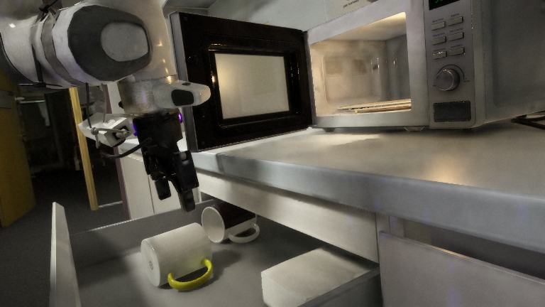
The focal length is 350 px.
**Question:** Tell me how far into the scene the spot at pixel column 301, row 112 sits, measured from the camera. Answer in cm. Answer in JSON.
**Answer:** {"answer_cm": 84.9}

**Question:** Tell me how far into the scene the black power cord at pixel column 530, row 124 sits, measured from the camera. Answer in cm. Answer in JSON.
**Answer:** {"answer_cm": 51.5}

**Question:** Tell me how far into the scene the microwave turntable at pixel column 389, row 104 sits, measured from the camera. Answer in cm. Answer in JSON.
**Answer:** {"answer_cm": 69.1}

